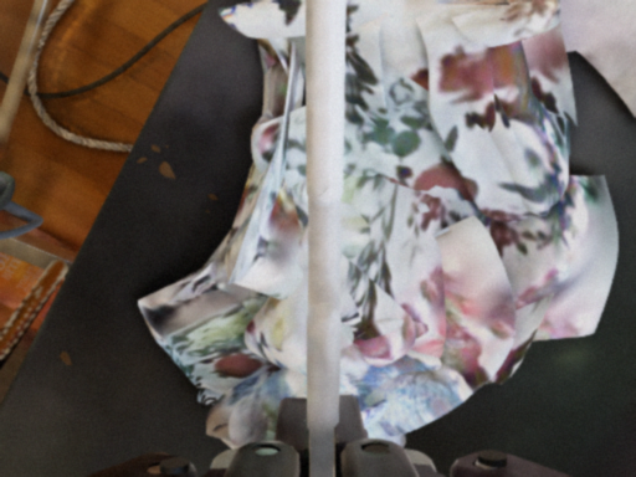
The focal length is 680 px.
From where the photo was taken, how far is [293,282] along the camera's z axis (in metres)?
0.493

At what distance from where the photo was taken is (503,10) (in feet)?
1.291

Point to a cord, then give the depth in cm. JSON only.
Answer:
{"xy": [96, 144], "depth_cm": 94.3}

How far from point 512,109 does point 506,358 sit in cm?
18.1

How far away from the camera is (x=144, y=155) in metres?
0.503

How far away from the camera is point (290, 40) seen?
44.5 centimetres

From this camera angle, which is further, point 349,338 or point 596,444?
point 596,444

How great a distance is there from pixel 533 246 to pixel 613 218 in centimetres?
7.4

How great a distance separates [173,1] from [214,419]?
584 millimetres

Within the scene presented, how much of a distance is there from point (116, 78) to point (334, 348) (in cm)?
86.9

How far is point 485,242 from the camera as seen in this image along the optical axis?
0.485 meters

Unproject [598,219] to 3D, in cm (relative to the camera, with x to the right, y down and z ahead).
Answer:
(20.3, -1.4, 49.2)

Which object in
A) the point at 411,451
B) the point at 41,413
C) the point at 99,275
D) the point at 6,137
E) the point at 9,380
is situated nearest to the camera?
the point at 411,451

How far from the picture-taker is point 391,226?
1.637ft

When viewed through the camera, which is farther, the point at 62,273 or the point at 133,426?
the point at 62,273

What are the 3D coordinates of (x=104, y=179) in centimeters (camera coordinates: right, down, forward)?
(-30.5, -8.5, 97.5)

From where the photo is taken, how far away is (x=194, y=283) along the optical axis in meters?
0.514

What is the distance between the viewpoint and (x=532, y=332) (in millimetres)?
495
